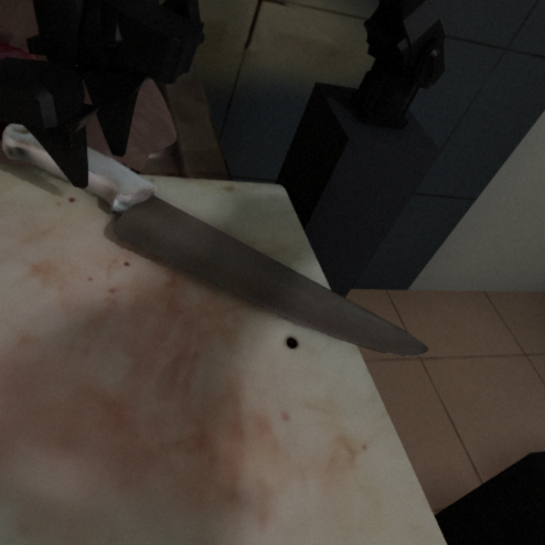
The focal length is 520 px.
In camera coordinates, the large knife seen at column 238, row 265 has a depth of 16 inches.
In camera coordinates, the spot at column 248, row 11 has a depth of 40 inches.
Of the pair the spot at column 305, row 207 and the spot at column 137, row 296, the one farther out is the spot at column 305, row 207.
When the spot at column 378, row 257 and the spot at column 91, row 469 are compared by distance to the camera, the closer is the spot at column 91, row 469.
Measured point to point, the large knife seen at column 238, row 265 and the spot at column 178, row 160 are 7 inches apart.
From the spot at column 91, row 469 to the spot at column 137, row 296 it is 5 inches.
